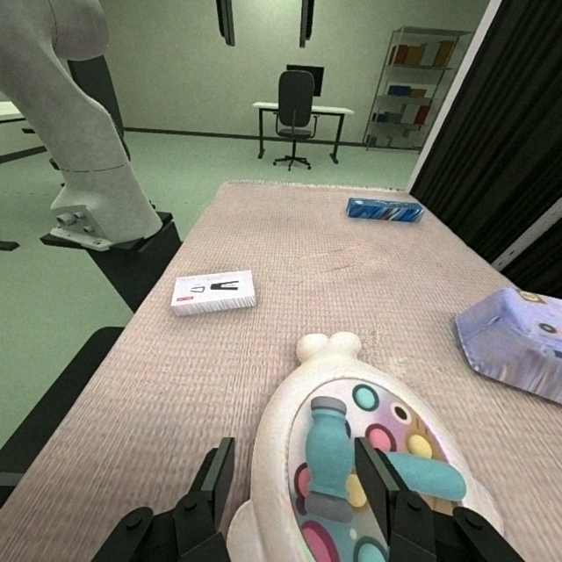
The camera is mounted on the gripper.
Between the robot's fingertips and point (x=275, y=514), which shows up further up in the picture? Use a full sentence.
The robot's fingertips are further up in the picture.

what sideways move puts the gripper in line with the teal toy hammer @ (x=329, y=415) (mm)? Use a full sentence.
The lateral offset of the teal toy hammer @ (x=329, y=415) from the gripper fingertips is 31 millimeters right.

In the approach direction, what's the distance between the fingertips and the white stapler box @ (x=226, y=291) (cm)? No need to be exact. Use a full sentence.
Projected onto the approach axis, the distance from the fingertips to the white stapler box @ (x=226, y=291) comes to 19 centimeters.

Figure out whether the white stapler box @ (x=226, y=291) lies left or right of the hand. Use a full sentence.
Compared with the jaws, the white stapler box @ (x=226, y=291) is off to the left.

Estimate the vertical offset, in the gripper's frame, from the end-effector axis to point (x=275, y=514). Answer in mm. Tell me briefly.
You'd move 64 millimeters down.

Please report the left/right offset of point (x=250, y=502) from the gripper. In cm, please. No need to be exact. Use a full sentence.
The left-right offset of point (x=250, y=502) with respect to the end effector is 3 centimeters left.

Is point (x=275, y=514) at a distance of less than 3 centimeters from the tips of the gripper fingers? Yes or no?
No

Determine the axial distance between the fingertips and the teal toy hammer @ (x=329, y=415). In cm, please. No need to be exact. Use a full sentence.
The forward offset of the teal toy hammer @ (x=329, y=415) from the gripper's fingertips along the gripper's axis is 4 centimeters.

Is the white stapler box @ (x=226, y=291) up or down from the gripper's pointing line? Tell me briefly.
It's up.

